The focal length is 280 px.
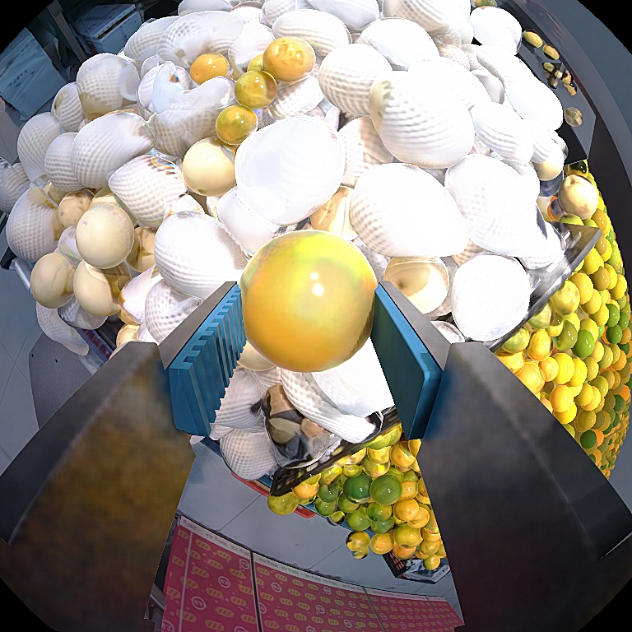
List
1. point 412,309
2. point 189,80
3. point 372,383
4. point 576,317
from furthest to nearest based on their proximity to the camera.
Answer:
point 576,317 → point 189,80 → point 372,383 → point 412,309

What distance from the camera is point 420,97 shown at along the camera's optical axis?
0.177 metres

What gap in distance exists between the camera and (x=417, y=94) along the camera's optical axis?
177 millimetres

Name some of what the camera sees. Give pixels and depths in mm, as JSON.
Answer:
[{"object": "green mandarin", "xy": [380, 486], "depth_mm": 403}, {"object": "cream round fruit", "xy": [585, 197], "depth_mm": 284}, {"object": "wrapped fruit", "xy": [429, 121], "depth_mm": 187}, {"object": "small orange mandarin", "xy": [322, 293], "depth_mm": 69}]

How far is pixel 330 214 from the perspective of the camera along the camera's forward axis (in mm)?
292

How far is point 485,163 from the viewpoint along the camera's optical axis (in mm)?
209

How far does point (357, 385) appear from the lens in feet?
0.674

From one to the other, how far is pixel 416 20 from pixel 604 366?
2.470ft

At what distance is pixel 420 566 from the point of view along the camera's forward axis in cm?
104.9

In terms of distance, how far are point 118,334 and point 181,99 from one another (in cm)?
35.3

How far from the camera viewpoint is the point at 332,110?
29.9 cm

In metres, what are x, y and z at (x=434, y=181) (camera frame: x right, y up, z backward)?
(0.108, 0.124, -0.224)

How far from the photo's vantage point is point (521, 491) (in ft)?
0.062

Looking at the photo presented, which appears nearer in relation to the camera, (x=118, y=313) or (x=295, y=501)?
(x=118, y=313)

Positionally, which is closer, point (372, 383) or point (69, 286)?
point (372, 383)

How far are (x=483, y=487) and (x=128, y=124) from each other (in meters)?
0.417

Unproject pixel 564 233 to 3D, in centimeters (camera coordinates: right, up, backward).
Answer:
(36.3, 12.1, -28.7)

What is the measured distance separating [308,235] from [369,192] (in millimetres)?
191
